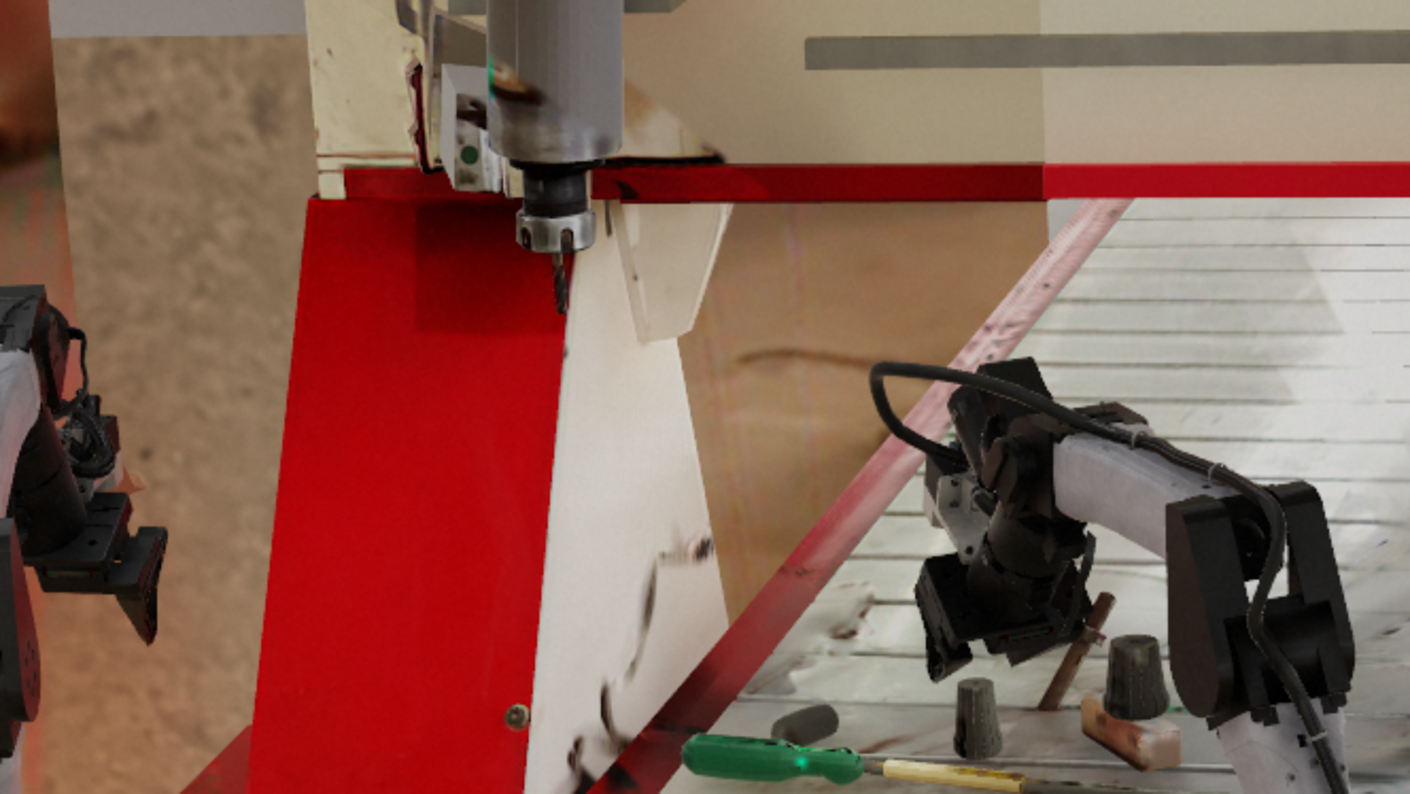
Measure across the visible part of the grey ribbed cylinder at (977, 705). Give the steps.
Physical size ≈ 5.5 cm
Edges: (977, 677), (977, 759)
Size in the image = 759 − 677 = 82 px
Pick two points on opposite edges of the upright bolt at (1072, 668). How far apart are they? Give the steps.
Physical size ≈ 9.1 cm
Edges: (1049, 710), (1113, 596)
Size in the image = √((1113 − 1049)² + (710 − 596)²) = 131 px
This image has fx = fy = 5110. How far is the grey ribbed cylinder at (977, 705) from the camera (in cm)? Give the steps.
Distance from the camera = focal length × physical size ÷ size in the image = 5110 × 5.5 ÷ 82 = 342.7 cm
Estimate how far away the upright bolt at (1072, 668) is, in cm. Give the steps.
Distance from the camera = focal length × physical size ÷ size in the image = 5110 × 9.1 ÷ 131 = 355.0 cm
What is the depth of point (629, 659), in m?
3.67
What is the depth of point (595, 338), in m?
3.57
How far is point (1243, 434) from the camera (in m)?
4.21
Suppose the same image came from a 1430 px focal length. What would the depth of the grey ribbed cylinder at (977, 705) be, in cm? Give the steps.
Distance from the camera = focal length × physical size ÷ size in the image = 1430 × 5.5 ÷ 82 = 95.9 cm
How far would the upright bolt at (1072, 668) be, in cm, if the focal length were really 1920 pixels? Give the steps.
Distance from the camera = focal length × physical size ÷ size in the image = 1920 × 9.1 ÷ 131 = 133.4 cm
